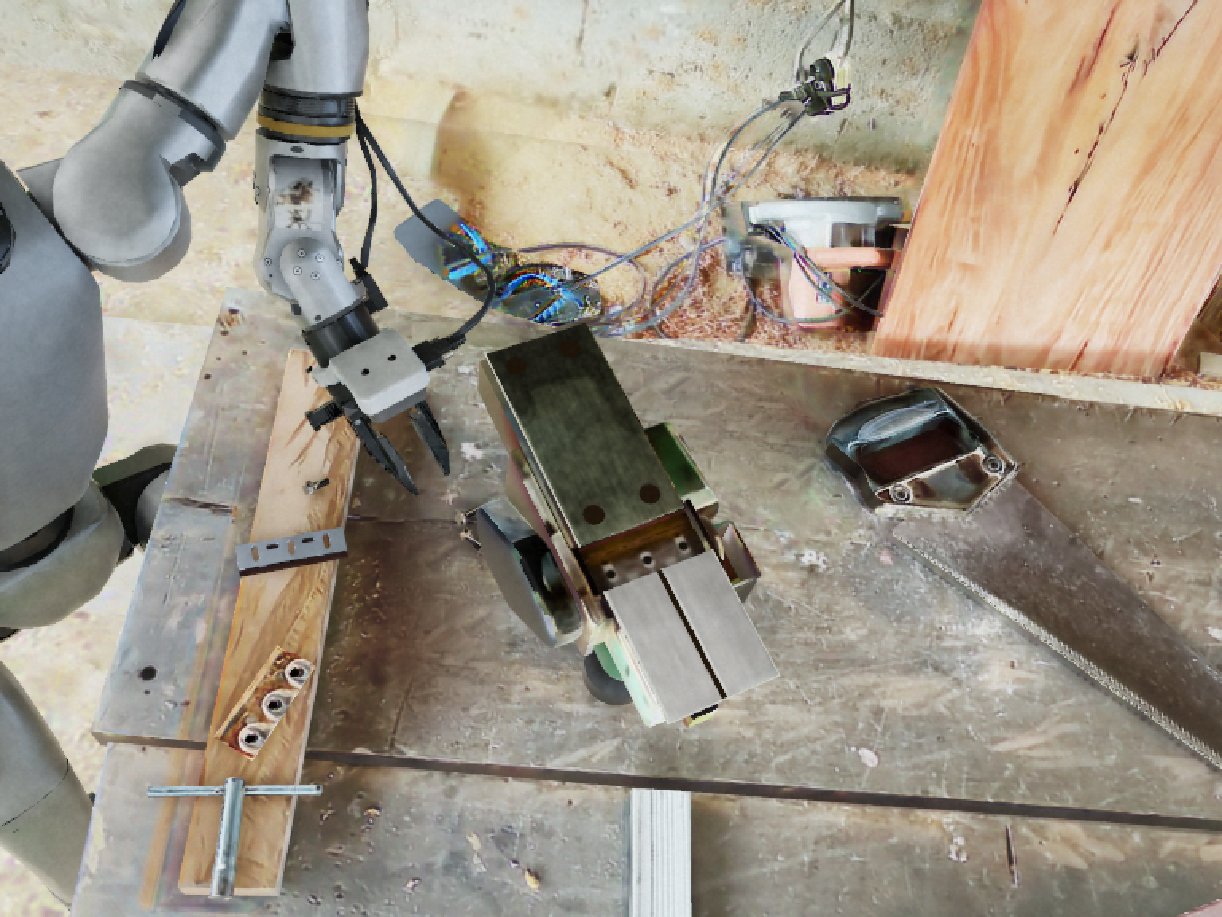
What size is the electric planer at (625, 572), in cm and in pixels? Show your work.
Real size ≈ 28.1 cm
Edge pixels: (495, 350), (710, 717)
Apparent size = √((710 - 495)² + (717 - 350)²) = 425 px
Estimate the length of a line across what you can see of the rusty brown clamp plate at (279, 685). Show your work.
Real size ≈ 7.4 cm
Edge pixels: (233, 749), (296, 654)
Apparent size = √((296 - 233)² + (749 - 654)²) = 114 px
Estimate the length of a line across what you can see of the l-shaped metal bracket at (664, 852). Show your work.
Real size ≈ 4.1 cm
Edge pixels: (630, 852), (690, 852)
Apparent size = 690 - 630 = 60 px
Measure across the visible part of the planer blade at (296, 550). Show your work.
Real size ≈ 7.6 cm
Edge pixels: (237, 561), (344, 542)
Apparent size = √((344 - 237)² + (561 - 542)²) = 109 px
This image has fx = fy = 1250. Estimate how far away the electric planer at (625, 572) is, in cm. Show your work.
Depth = focal length × real size / apparent size = 1250 × 28.1 / 425 = 82.6 cm
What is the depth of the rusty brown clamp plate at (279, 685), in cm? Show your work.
Depth = focal length × real size / apparent size = 1250 × 7.4 / 114 = 81.1 cm
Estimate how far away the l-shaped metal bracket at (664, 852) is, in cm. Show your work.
Depth = focal length × real size / apparent size = 1250 × 4.1 / 60 = 85.4 cm
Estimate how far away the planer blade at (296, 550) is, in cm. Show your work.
Depth = focal length × real size / apparent size = 1250 × 7.6 / 109 = 87.2 cm
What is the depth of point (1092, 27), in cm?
168.7
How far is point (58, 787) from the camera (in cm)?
104.3
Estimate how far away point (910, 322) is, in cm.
200.9
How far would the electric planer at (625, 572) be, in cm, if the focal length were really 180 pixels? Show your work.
Depth = focal length × real size / apparent size = 180 × 28.1 / 425 = 11.9 cm
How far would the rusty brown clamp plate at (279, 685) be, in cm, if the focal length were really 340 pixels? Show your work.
Depth = focal length × real size / apparent size = 340 × 7.4 / 114 = 22.1 cm
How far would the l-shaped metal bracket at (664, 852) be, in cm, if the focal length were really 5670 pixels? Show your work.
Depth = focal length × real size / apparent size = 5670 × 4.1 / 60 = 387.4 cm
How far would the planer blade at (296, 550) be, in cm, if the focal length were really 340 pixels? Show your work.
Depth = focal length × real size / apparent size = 340 × 7.6 / 109 = 23.7 cm
